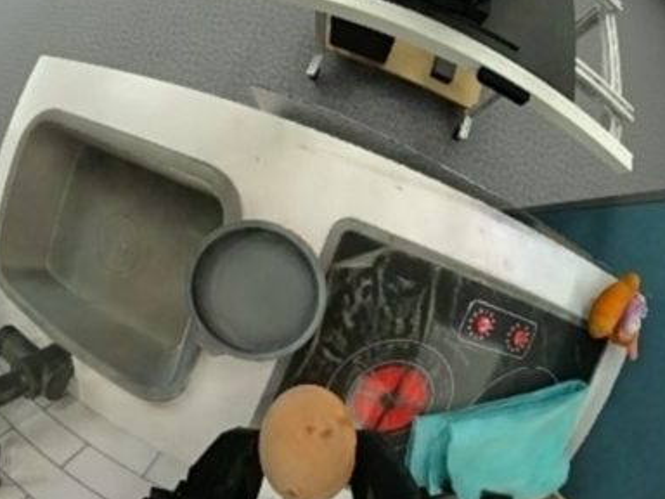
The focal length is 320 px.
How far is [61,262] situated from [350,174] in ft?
1.008

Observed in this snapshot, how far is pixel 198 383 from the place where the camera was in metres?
0.198

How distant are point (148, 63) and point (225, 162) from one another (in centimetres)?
95.5

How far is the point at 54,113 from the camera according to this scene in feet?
0.574

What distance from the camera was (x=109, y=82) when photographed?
18.2cm

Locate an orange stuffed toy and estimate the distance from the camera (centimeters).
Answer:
[617, 321], 18.5 centimeters

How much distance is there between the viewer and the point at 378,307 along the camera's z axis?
0.196m

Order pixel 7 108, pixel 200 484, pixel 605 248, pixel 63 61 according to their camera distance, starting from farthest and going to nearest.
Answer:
pixel 7 108
pixel 605 248
pixel 63 61
pixel 200 484

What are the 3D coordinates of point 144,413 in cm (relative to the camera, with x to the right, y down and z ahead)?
(-14.4, 13.2, 19.8)

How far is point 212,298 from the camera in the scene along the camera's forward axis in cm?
14.2

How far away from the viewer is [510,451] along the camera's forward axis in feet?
0.623

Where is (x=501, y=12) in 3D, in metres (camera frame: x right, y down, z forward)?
(0.152, -0.201, 0.196)

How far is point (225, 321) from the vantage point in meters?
0.143

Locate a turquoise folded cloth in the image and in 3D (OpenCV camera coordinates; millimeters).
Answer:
[477, 453], at (110, 154, 189)

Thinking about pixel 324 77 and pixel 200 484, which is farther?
pixel 324 77

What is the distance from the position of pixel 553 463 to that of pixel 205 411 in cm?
30.1

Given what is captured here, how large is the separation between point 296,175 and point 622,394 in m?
0.406

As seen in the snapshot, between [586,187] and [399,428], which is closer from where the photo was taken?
[399,428]

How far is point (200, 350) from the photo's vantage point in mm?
194
